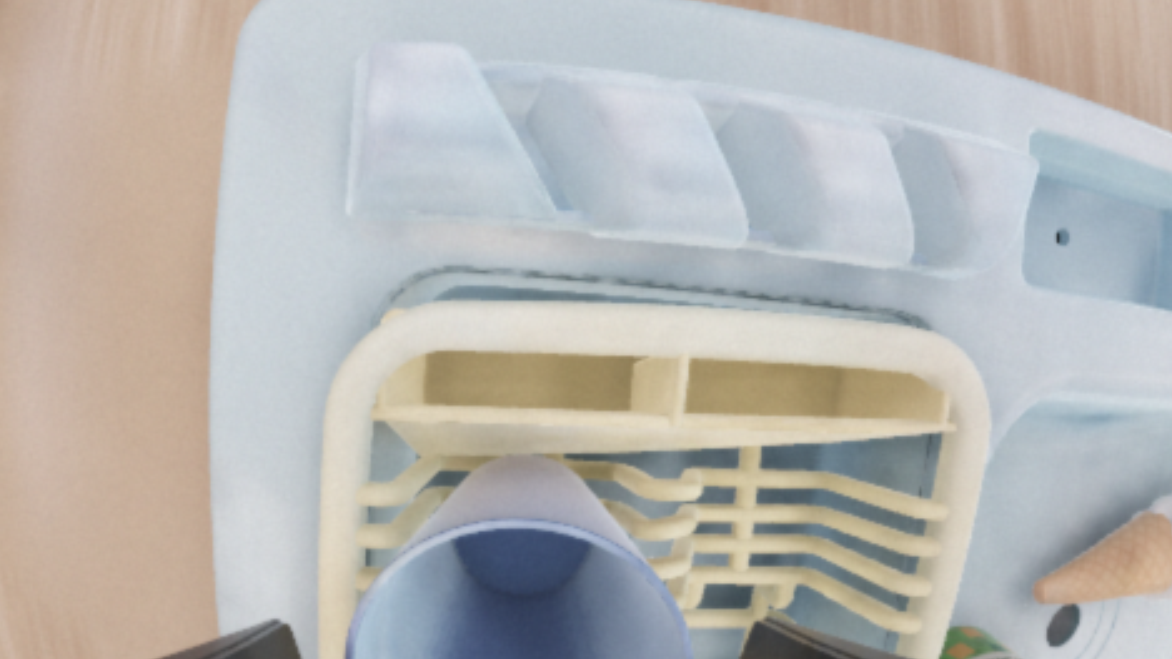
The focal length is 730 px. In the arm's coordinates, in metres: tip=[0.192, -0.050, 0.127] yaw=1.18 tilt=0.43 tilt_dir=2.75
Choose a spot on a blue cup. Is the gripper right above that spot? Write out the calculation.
Blue cup: at (502, 580)
Going straight down, the gripper lands at: (517, 512)
Gap right in the image ~ -0.003 m
Gap up in the image ~ -0.016 m
Image right, in the arm's axes = (cos(yaw), sin(yaw)) = (cos(1.18), sin(1.18)) = (0.381, 0.925)
Image up, in the arm's axes = (-sin(yaw), cos(yaw)) = (-0.925, 0.381)
Move = gap right * image right + gap up * image up = -0.003 * (0.381, 0.925) + (-0.016) * (-0.925, 0.381) = (0.014, -0.009) m
Goal = tip + move = (0.192, -0.050) + (0.014, -0.009) = (0.206, -0.059) m
Length of the move = sqrt(0.014**2 + (-0.009)**2) = 0.017 m
Lined up (within 0.02 m)? 0.017 < 0.02, so yes
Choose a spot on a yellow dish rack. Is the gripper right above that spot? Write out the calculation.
Yellow dish rack: at (464, 417)
Going straight down, the gripper lands at: (517, 512)
Gap right in the image ~ -0.010 m
Gap up in the image ~ 0.029 m
Image right, in the arm's axes = (cos(yaw), sin(yaw)) = (cos(1.18), sin(1.18)) = (0.381, 0.925)
Image up, in the arm's axes = (-sin(yaw), cos(yaw)) = (-0.925, 0.381)
Move = gap right * image right + gap up * image up = -0.010 * (0.381, 0.925) + 0.029 * (-0.925, 0.381) = (-0.031, 0.002) m
Goal = tip + move = (0.192, -0.050) + (-0.031, 0.002) = (0.161, -0.048) m
Length of the move = sqrt((-0.031)**2 + 0.002**2) = 0.031 m
Lined up (within 0.02 m)? 0.031 >= 0.02, so no
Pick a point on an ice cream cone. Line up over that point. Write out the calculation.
Ice cream cone: at (1133, 557)
Going straight down, the gripper lands at: (517, 512)
Gap right in the image ~ 0.201 m
Gap up in the image ~ -0.029 m
Image right, in the arm's axes = (cos(yaw), sin(yaw)) = (cos(1.18), sin(1.18)) = (0.381, 0.925)
Image up, in the arm's axes = (-sin(yaw), cos(yaw)) = (-0.925, 0.381)
Move = gap right * image right + gap up * image up = 0.201 * (0.381, 0.925) + (-0.029) * (-0.925, 0.381) = (0.103, 0.175) m
Goal = tip + move = (0.192, -0.050) + (0.103, 0.175) = (0.295, 0.125) m
Length of the move = sqrt(0.103**2 + 0.175**2) = 0.203 m
Already lined up (within 0.02 m)? 0.203 >= 0.02, so no
